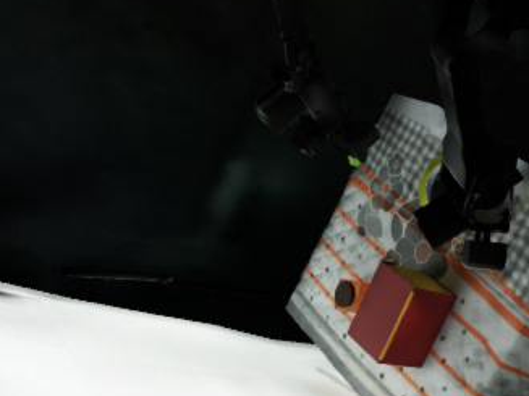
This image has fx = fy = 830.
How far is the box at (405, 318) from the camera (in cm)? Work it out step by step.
True size ≈ 13.9 cm
Endpoints: (362, 297), (438, 335)
Size in the image = sqrt((438 - 362)^2 + (335 - 297)^2) = 85 px
Depth = focal length * true size / size in the image = 830 * 13.9 / 85 = 135.7 cm
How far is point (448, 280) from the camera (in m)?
1.376
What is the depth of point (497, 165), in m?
1.030
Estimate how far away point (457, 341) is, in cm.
134.4
